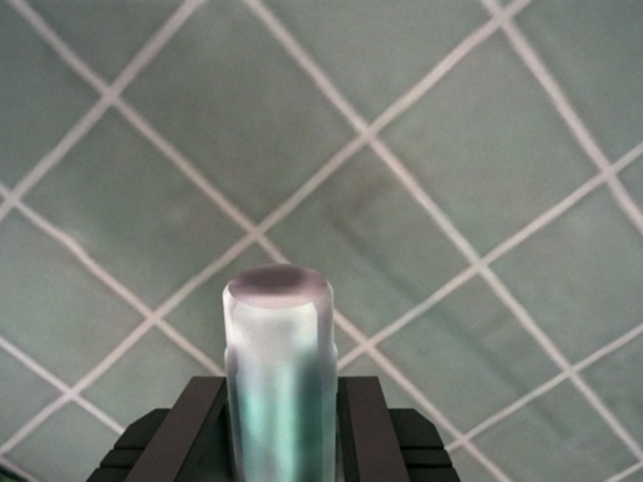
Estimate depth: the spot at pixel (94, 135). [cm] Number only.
12.7
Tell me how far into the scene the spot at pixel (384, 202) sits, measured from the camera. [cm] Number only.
13.4
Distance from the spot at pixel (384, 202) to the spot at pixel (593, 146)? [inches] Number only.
2.1
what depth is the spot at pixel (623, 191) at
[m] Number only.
0.133
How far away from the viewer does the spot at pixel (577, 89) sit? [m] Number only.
0.123
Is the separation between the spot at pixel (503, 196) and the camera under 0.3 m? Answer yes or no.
Yes.
